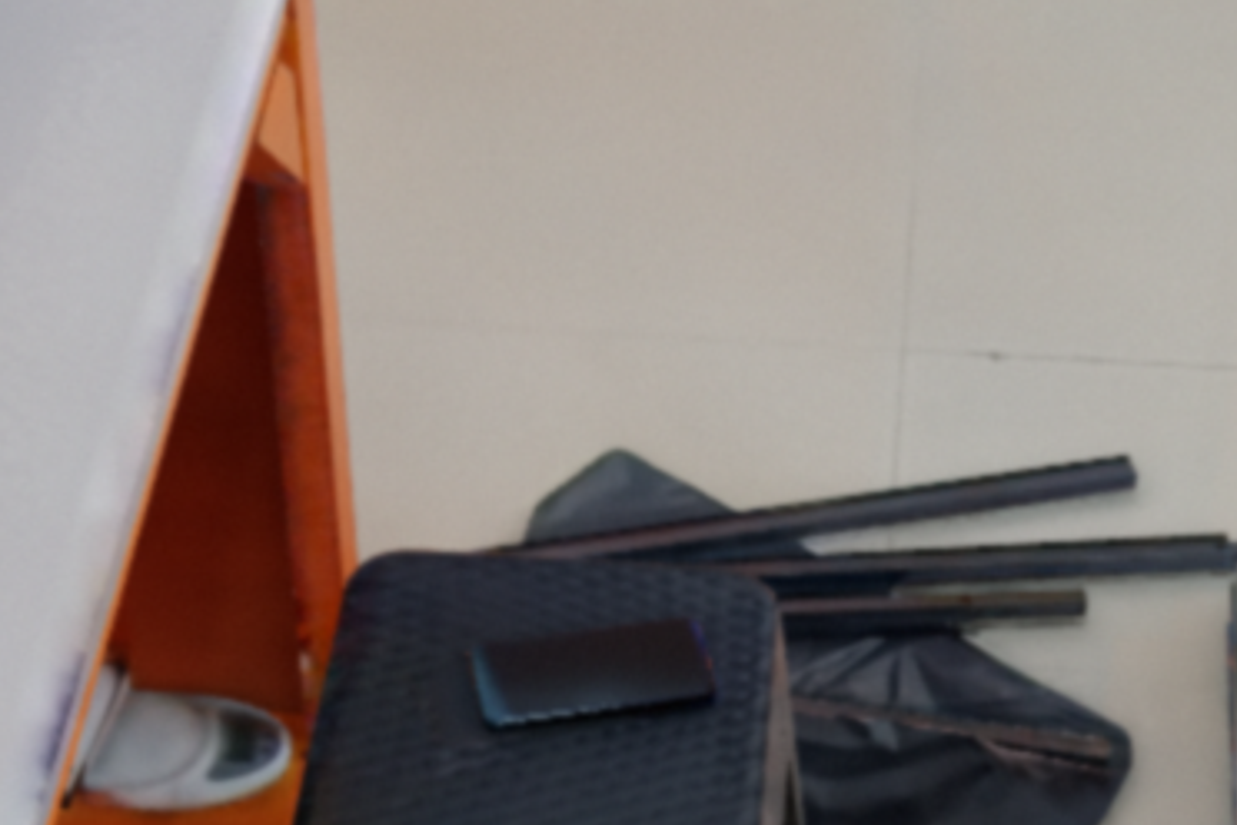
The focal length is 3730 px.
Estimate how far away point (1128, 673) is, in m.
3.050
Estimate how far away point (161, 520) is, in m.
2.651
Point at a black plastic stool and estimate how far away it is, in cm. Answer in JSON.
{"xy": [397, 800], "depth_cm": 222.8}
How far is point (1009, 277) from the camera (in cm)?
343.6
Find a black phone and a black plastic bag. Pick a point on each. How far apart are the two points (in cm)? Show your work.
Black phone: pixel (620, 660), depth ≈ 230.6 cm
Black plastic bag: pixel (916, 780), depth ≈ 283.8 cm
Difference in the image plane ≈ 22.3 cm
Depth difference = 283.8 − 230.6 = 53.2 cm
Distance = √(difference in the image plane² + depth difference²) = √(22.3² + 53.2²) = 57.7 cm
